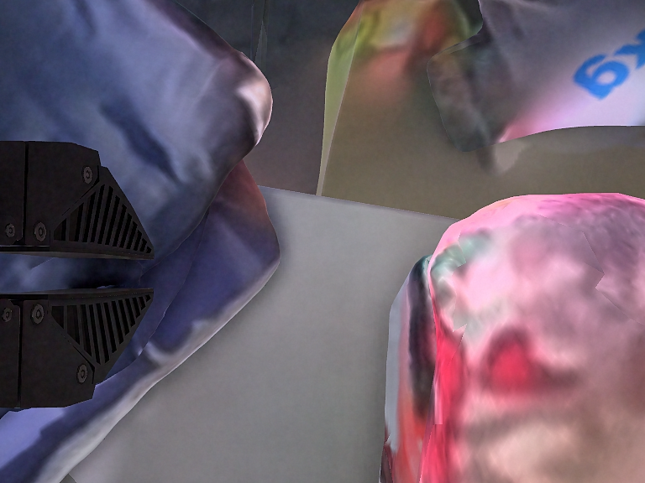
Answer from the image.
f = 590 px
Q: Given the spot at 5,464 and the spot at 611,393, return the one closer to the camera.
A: the spot at 611,393
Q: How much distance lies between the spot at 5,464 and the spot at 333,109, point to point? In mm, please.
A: approx. 557 mm
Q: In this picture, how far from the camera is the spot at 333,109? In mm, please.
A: approx. 700 mm
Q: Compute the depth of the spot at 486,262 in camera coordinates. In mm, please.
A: approx. 162 mm
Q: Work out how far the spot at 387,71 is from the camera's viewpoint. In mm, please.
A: approx. 619 mm
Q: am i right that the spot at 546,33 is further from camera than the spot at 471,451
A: yes
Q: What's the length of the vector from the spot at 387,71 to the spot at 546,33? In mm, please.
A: approx. 161 mm
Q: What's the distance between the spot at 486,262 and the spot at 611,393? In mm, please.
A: approx. 45 mm
